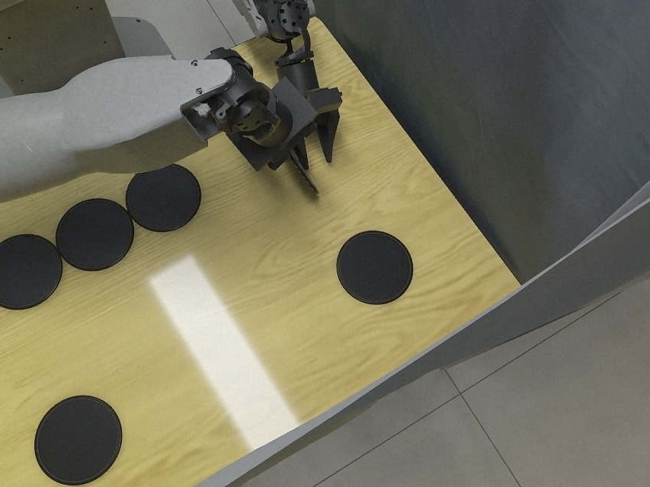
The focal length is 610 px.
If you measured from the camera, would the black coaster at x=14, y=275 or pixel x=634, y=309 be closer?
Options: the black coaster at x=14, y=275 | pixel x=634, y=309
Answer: the black coaster at x=14, y=275
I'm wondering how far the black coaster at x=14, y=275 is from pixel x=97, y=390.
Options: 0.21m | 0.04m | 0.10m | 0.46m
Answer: 0.21m
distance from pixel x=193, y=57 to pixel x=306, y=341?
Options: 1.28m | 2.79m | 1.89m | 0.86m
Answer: 1.28m
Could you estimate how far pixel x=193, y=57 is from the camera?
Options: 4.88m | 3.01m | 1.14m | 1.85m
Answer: 1.85m
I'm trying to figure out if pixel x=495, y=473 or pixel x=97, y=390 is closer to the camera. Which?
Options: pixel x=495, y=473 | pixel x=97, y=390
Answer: pixel x=97, y=390
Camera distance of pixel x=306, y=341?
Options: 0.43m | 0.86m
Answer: 0.86m
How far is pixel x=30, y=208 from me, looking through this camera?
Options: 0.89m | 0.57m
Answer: 0.89m
